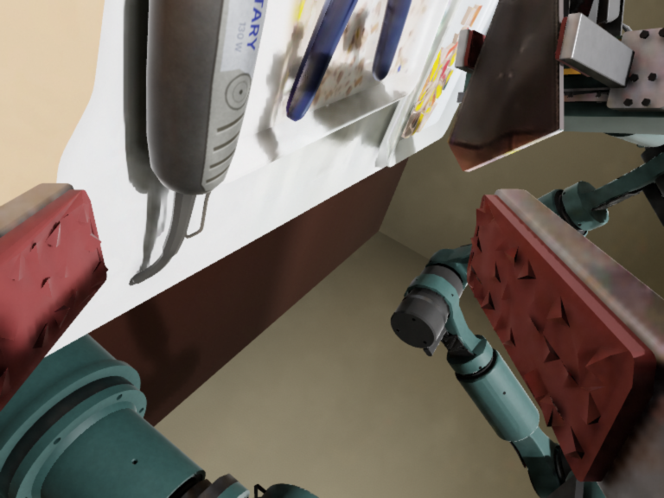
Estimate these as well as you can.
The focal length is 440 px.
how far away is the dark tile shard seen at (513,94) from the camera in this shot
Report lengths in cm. The dark tile shard seen at (513,94) sits about 20.9 cm away.
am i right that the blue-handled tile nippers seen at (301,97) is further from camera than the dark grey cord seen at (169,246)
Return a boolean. true
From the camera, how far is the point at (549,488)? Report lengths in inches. Close to 23.8 in.
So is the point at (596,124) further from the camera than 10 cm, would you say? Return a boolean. true
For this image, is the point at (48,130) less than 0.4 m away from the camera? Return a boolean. true
